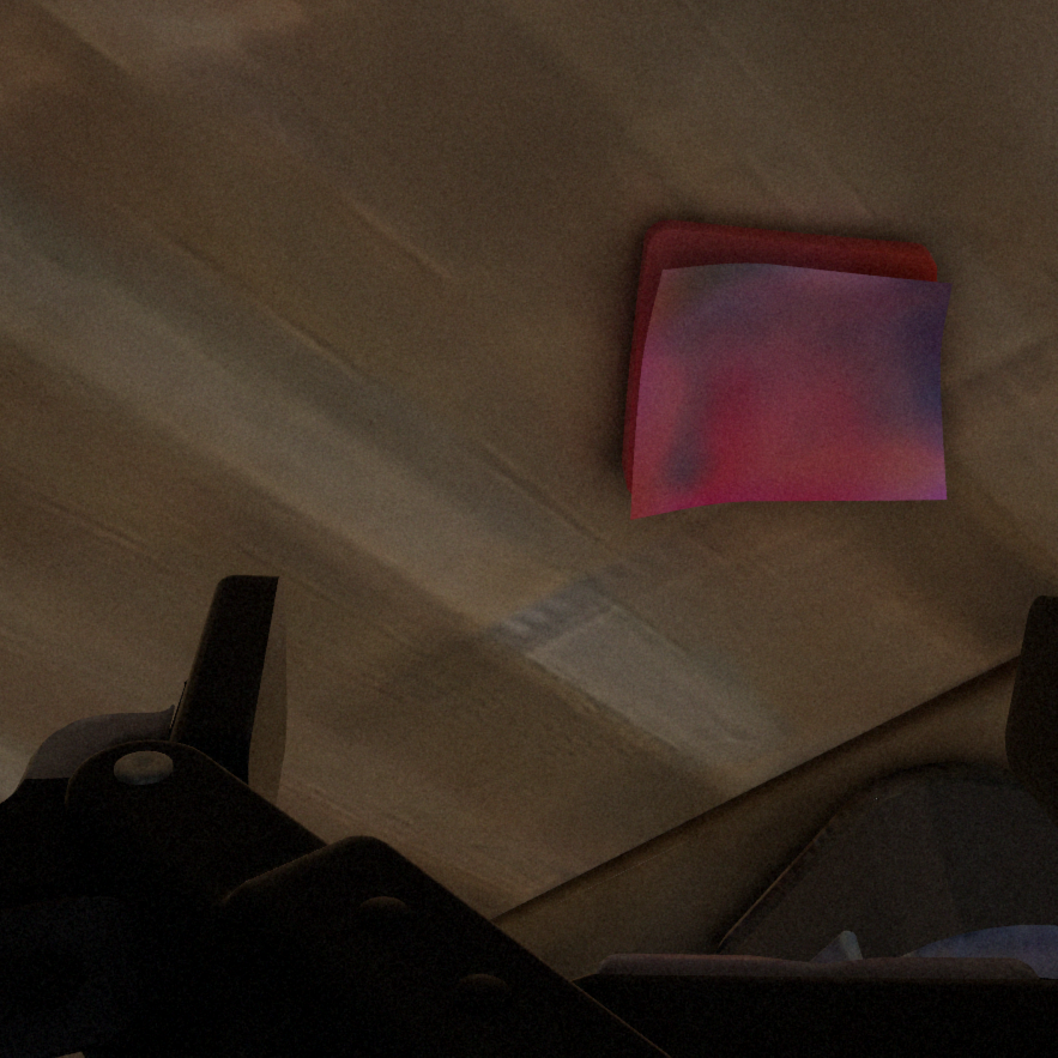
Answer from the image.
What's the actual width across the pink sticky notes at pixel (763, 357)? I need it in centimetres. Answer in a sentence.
I'd estimate 6.0cm.
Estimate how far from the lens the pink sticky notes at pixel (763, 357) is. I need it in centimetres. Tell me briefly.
Roughly 25.9cm from the viewpoint.
